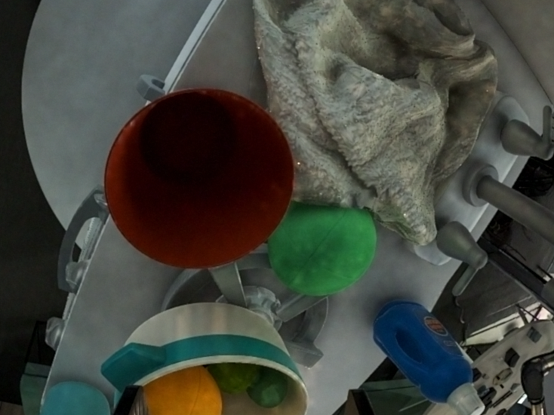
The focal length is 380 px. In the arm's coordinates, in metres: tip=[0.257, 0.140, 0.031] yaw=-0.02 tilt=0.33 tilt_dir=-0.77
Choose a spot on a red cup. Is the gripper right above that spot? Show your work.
Red cup: at (177, 148)
Spot straight below the gripper: (212, 269)
Gap right in the image: about -0.014 m
Gap up in the image: about 0.072 m
Image right, in the arm's axes = (cos(yaw), sin(yaw)) = (cos(-0.02), sin(-0.02)) = (1.000, -0.020)
Image up, in the arm's axes = (-sin(yaw), cos(yaw)) = (0.020, 1.000)
Move = gap right * image right + gap up * image up = -0.014 * (1.000, -0.020) + 0.072 * (0.020, 1.000) = (-0.013, 0.072) m
Goal = tip + move = (0.257, 0.140) + (-0.013, 0.072) = (0.244, 0.212) m
Length of the move = sqrt((-0.013)^2 + 0.072^2) = 0.073 m
Lined up (within 0.02 m)? 0.073 >= 0.02, so no
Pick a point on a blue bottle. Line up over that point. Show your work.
Blue bottle: at (420, 330)
Spot straight below the gripper: (212, 269)
Gap right in the image: about 0.160 m
Gap up in the image: about -0.076 m
Image right, in the arm's axes = (cos(yaw), sin(yaw)) = (cos(-0.02), sin(-0.02)) = (1.000, -0.020)
Image up, in the arm's axes = (-sin(yaw), cos(yaw)) = (0.020, 1.000)
Move = gap right * image right + gap up * image up = 0.160 * (1.000, -0.020) + (-0.076) * (0.020, 1.000) = (0.158, -0.079) m
Goal = tip + move = (0.257, 0.140) + (0.158, -0.079) = (0.415, 0.061) m
Length of the move = sqrt(0.158^2 + (-0.079)^2) = 0.177 m
Lined up already (within 0.02 m)? 0.177 >= 0.02, so no
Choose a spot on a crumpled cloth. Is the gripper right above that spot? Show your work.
Crumpled cloth: at (407, 78)
Spot straight below the gripper: (212, 269)
Gap right in the image: about 0.131 m
Gap up in the image: about 0.114 m
Image right, in the arm's axes = (cos(yaw), sin(yaw)) = (cos(-0.02), sin(-0.02)) = (1.000, -0.020)
Image up, in the arm's axes = (-sin(yaw), cos(yaw)) = (0.020, 1.000)
Move = gap right * image right + gap up * image up = 0.131 * (1.000, -0.020) + 0.114 * (0.020, 1.000) = (0.133, 0.111) m
Goal = tip + move = (0.257, 0.140) + (0.133, 0.111) = (0.390, 0.251) m
Length of the move = sqrt(0.133^2 + 0.111^2) = 0.173 m
Lined up (within 0.02 m)? 0.173 >= 0.02, so no
